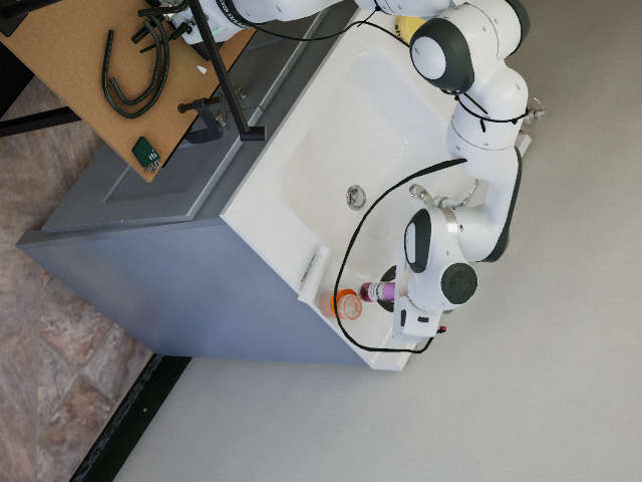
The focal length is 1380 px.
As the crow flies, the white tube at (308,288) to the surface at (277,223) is 0.14 metres.
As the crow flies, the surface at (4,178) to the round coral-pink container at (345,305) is 1.01 metres.
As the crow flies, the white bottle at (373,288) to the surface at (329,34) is 0.56 metres.
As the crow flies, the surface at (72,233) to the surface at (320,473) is 0.80 metres.
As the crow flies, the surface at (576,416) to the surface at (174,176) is 1.00 metres.
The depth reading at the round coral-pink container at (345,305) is 2.63 metres.
